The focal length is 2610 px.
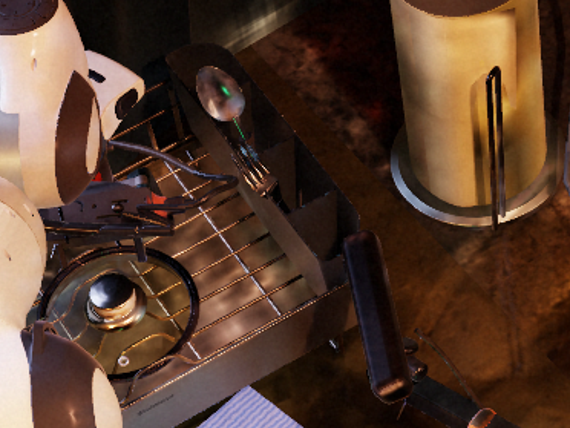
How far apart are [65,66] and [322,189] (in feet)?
1.334

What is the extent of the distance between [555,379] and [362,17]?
1.645 ft

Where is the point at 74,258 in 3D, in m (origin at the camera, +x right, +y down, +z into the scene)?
(-0.200, 0.042, 2.478)

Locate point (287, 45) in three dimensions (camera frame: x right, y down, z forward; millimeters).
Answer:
(2, -175, 2725)

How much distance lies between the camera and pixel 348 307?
2.401 meters

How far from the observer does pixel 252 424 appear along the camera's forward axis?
7.999 feet

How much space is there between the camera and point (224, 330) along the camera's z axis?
249.7 centimetres

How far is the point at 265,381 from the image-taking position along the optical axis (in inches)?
97.19

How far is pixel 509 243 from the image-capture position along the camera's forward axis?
2.534 metres

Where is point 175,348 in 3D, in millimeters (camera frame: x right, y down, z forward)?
(-101, 124, 2403)

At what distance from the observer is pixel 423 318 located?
8.174ft

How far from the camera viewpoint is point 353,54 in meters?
2.706

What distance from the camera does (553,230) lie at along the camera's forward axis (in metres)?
2.537

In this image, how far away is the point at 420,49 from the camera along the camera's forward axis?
2.388 m
